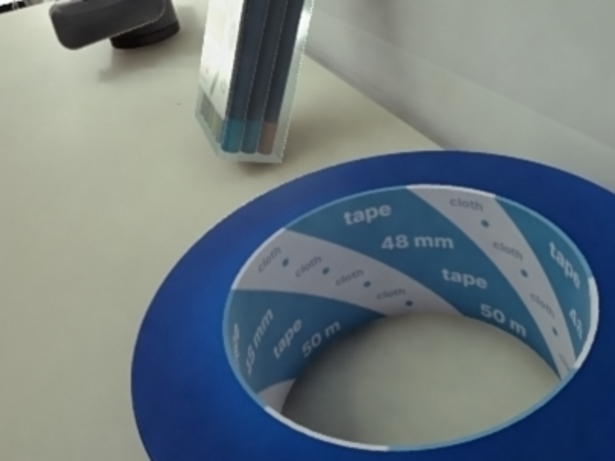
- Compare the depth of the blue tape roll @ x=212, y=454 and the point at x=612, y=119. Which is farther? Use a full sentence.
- In this photo, of the blue tape roll @ x=212, y=454 and the point at x=612, y=119, the more distant one is the point at x=612, y=119.
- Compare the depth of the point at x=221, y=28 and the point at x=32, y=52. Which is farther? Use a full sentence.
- In this photo, of the point at x=221, y=28 and the point at x=32, y=52, the more distant one is the point at x=32, y=52.
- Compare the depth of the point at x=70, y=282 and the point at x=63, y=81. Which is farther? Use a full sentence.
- In this photo, of the point at x=70, y=282 and the point at x=63, y=81, the more distant one is the point at x=63, y=81.
